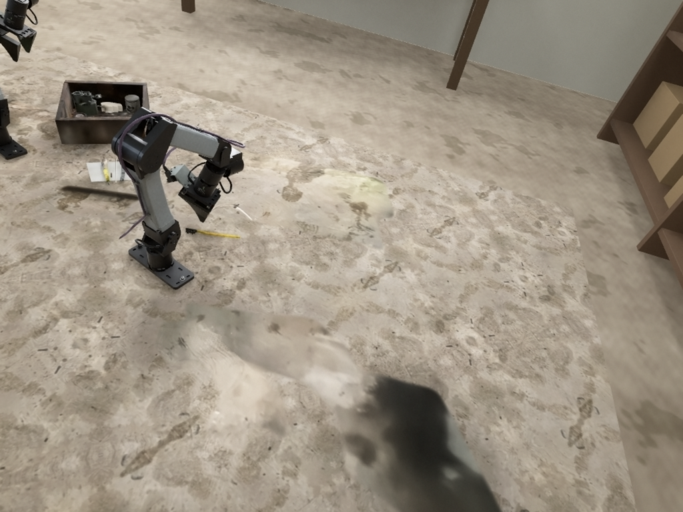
the spot at pixel (109,167) farther than the spot at pixel (155,154) by (mm): 552
the spot at pixel (141,183) vs the spot at pixel (165,277) nearer camera: spot at pixel (141,183)
the spot at pixel (162,270) camera depth (mm): 1213
the spot at pixel (221,164) camera distance (mm): 1191
spatial distance the spot at pixel (165,277) to the spot at pixel (155,154) (mm): 377
3D dist the spot at pixel (228,145) to the spot at pixel (141,183) (mm): 268
